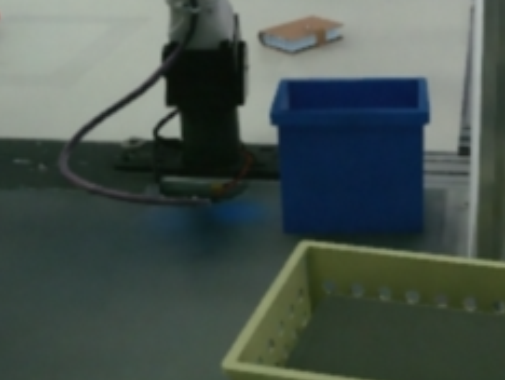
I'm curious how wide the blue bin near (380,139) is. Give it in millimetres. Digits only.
130
